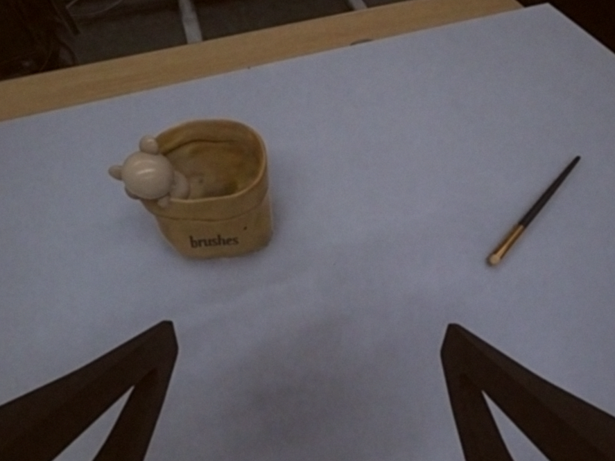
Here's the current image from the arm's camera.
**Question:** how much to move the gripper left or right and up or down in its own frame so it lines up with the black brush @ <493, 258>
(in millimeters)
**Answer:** Right by 135 millimeters and down by 52 millimeters

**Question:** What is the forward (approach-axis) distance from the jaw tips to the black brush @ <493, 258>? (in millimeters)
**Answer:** 138 millimeters

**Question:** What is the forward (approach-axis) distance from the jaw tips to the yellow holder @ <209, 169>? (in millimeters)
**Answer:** 170 millimeters

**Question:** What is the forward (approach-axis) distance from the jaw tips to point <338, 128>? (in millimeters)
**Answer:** 256 millimeters

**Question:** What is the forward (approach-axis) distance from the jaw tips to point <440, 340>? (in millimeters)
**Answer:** 90 millimeters

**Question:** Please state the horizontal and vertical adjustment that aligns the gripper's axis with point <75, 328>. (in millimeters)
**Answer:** Left by 164 millimeters and down by 83 millimeters

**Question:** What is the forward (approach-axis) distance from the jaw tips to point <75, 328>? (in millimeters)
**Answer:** 87 millimeters

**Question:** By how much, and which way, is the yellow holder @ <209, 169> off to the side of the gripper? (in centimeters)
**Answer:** Left by 8.3 centimeters

